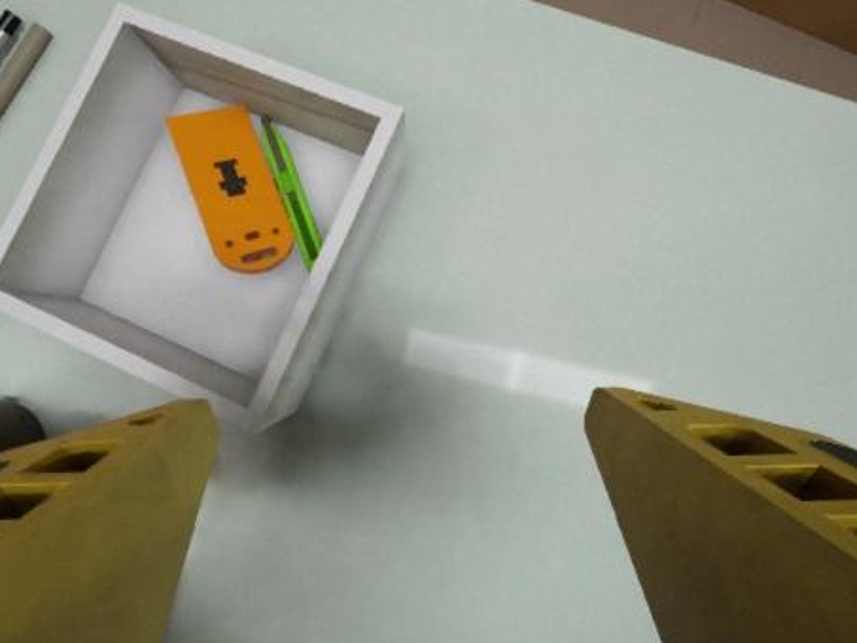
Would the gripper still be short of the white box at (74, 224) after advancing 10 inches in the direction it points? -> No.
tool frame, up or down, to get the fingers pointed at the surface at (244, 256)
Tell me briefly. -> Go down.
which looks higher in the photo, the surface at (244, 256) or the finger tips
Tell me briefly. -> In the photo, the surface at (244, 256) appears higher than the finger tips.
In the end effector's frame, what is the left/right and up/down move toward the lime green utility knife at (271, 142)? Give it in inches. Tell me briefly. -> Jog 2.8 inches to the left and 1.3 inches up.
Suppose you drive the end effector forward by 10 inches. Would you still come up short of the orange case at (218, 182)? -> No.
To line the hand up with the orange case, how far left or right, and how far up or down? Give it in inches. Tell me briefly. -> That's 3.9 inches to the left and 0.7 inches up.
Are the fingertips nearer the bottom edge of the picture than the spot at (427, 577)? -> No.
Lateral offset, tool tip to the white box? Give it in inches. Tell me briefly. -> 7.0 inches to the left or so.
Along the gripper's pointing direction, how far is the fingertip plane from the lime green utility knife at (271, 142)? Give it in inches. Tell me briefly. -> The lime green utility knife at (271, 142): 7.0 inches.
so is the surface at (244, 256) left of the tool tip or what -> Yes.
